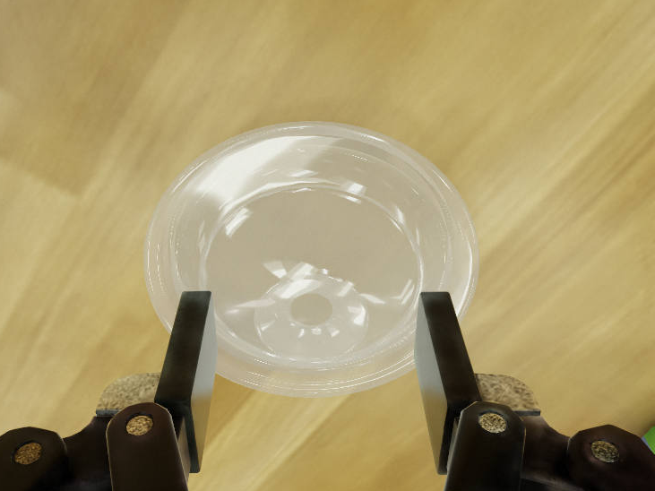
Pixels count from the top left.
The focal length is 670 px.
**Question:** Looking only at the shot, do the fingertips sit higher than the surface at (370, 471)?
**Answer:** Yes.

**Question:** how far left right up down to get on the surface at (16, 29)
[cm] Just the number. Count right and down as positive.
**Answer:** (-7.3, -6.4)

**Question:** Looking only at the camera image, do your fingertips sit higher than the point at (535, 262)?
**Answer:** No.

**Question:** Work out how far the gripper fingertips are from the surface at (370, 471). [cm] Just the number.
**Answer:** 10.7

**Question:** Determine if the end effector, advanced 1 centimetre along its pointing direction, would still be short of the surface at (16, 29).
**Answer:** Yes.

